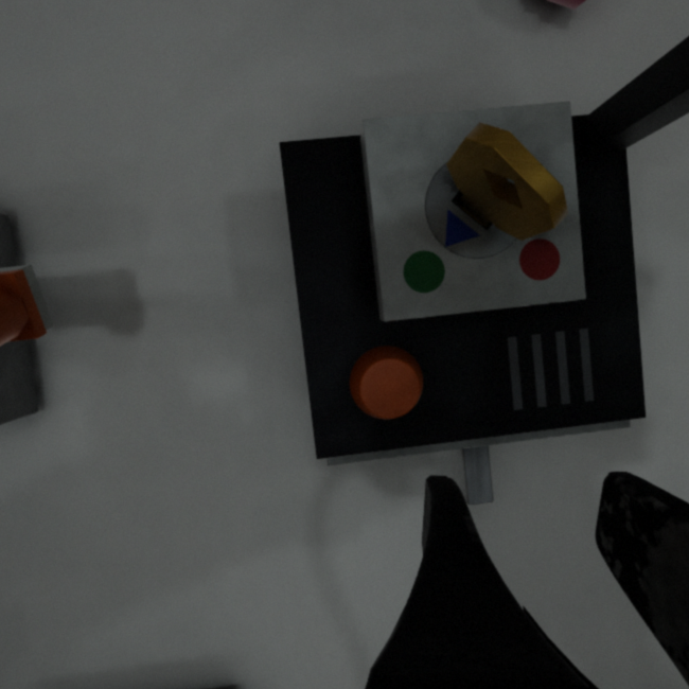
### I want to know how far the black box at column 373, row 285 is from the camera. Use inches. Round it. Number only.
6

### Is it the point at column 271, row 174 or the key at column 492, row 199 that's closer to the camera?
key at column 492, row 199

### What is the distance between the camera and the point at column 586, row 453? Use inches. Round it. Number only.
8

